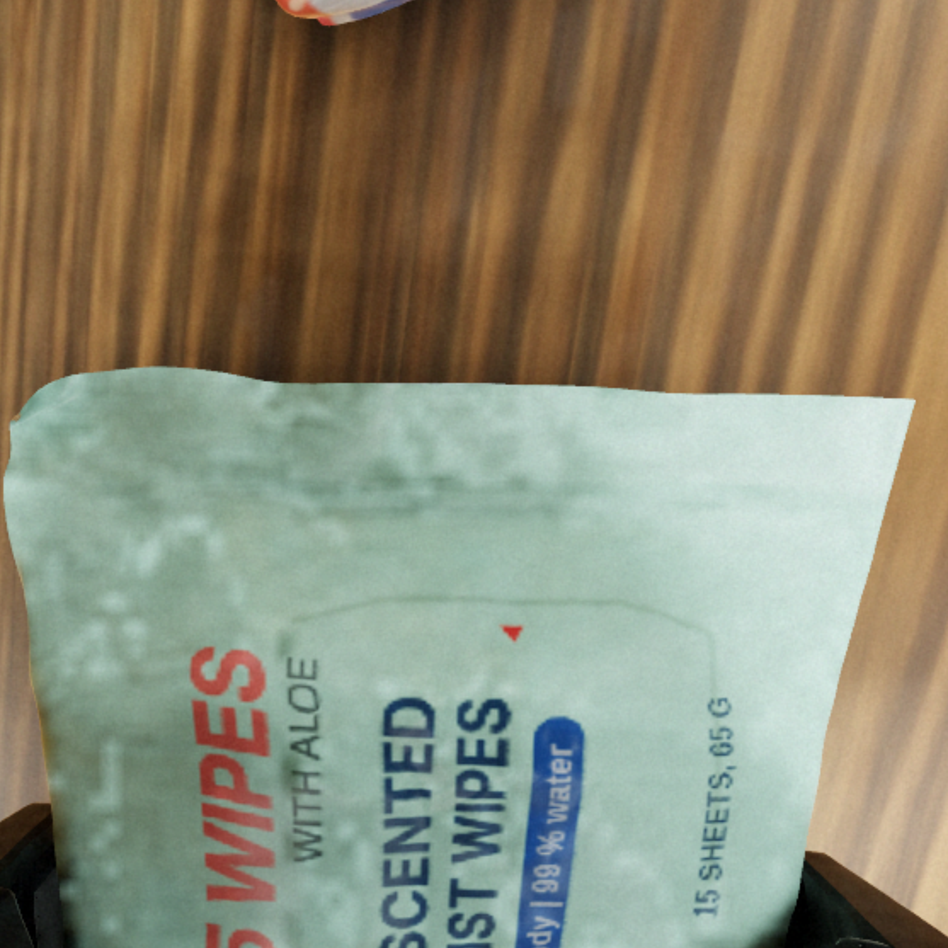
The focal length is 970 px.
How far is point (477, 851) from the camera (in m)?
0.081
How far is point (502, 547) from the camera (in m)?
0.085
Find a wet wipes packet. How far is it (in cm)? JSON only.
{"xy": [334, 732], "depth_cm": 7.7}
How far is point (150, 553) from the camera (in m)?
0.082
